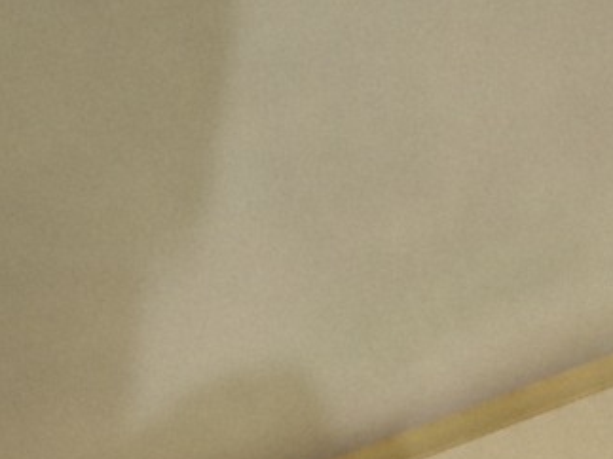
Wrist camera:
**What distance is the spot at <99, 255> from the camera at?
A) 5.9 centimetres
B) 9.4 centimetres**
B) 9.4 centimetres

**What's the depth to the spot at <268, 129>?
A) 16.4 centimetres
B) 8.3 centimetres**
B) 8.3 centimetres

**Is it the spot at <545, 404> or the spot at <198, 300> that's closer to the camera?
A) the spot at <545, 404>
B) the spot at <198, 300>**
B) the spot at <198, 300>

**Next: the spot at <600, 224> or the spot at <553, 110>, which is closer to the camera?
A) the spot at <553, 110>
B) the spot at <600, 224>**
A) the spot at <553, 110>

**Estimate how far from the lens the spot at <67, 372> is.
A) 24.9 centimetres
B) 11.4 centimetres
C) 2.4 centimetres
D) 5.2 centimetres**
B) 11.4 centimetres

